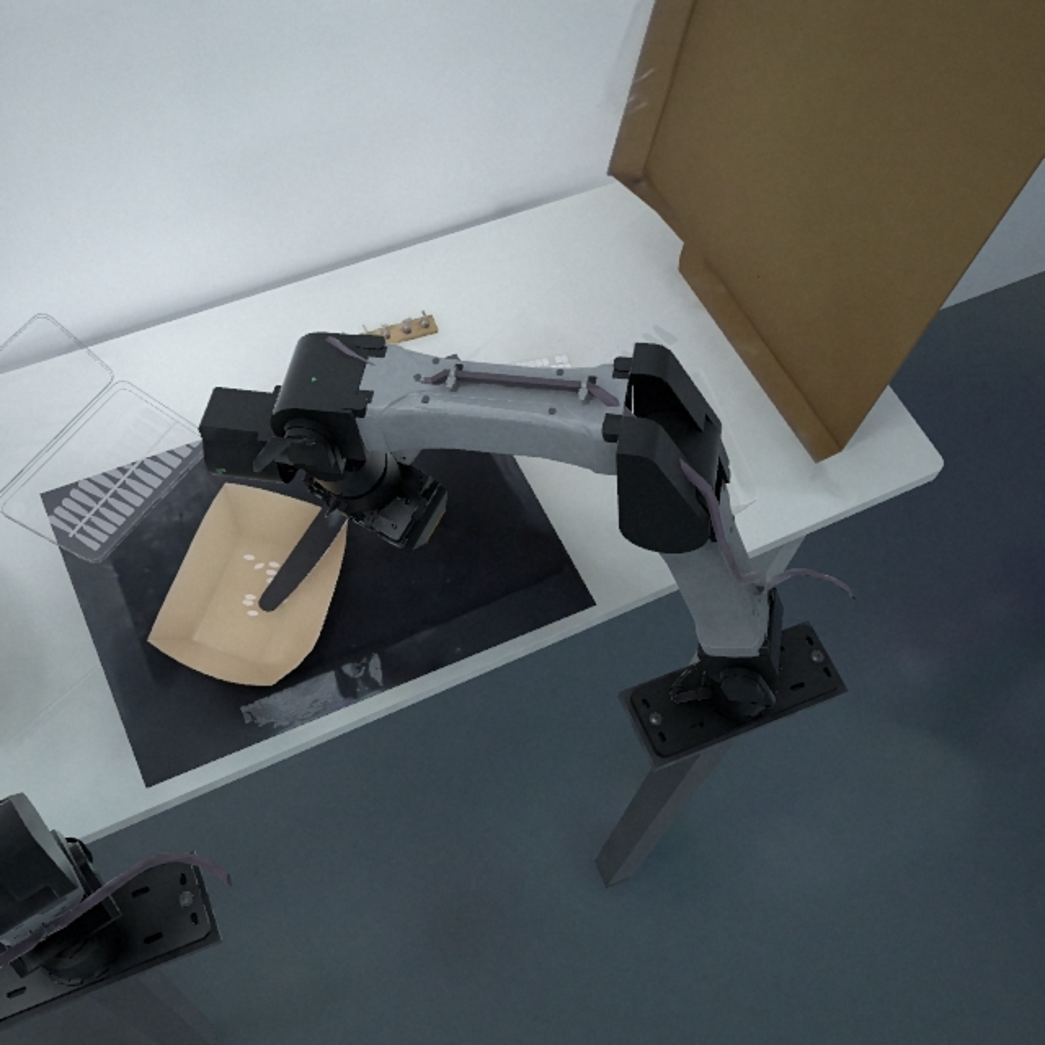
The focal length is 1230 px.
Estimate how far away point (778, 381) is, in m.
1.370
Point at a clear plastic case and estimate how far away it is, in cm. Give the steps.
Position in the image: (40, 399)
Edges: (11, 520), (117, 380)
Span in pixels = √((117 - 11)² + (520 - 380)²) = 176 px
Actual span ≈ 18.0 cm
Distance = focal length · actual span / span in pixels = 1230 · 18.0 / 176 = 125.8 cm
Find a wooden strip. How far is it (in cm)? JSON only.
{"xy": [394, 337], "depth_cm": 134.6}
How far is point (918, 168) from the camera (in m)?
1.096
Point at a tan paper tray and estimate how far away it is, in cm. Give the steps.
Position in the image: (198, 596)
Edges: (214, 677), (295, 499)
Span in pixels = √((295 - 214)² + (677 - 499)²) = 196 px
Actual span ≈ 19.2 cm
Distance = focal length · actual span / span in pixels = 1230 · 19.2 / 196 = 120.5 cm
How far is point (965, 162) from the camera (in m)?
1.044
